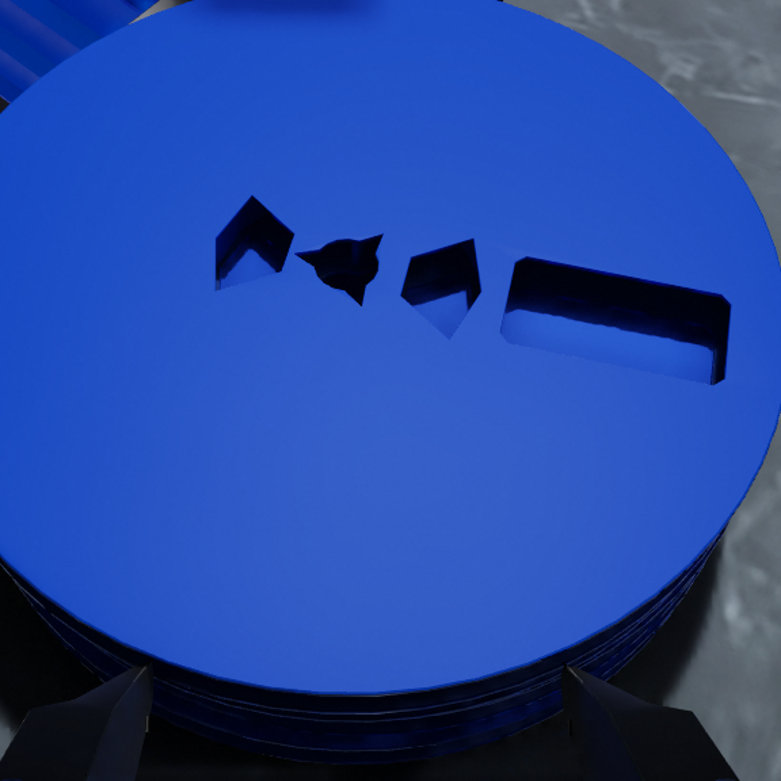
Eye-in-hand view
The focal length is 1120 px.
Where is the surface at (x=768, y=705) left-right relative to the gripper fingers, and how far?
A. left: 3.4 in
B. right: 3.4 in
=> B
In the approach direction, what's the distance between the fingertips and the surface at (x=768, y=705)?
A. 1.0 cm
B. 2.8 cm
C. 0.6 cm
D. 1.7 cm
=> B
